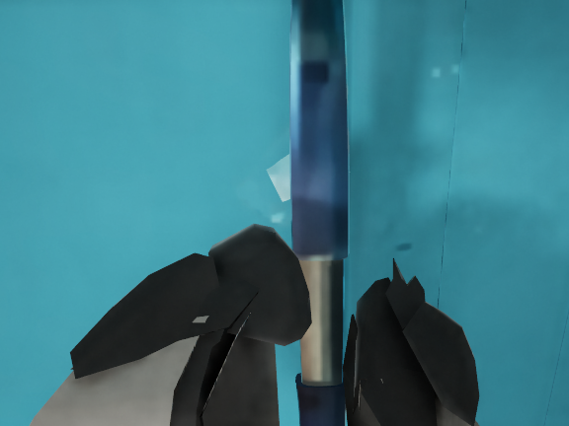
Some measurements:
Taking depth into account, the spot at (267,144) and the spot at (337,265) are 3.7 cm apart.
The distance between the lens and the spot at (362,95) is 14.1 cm.
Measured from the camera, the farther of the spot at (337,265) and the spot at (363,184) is the spot at (363,184).
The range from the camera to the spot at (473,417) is 9.8 cm.
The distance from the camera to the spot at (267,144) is 14.7 cm.
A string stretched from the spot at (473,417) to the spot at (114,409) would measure 4.4 cm.
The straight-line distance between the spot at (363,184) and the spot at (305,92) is 4.9 cm.
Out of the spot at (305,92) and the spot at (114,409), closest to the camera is the spot at (114,409).
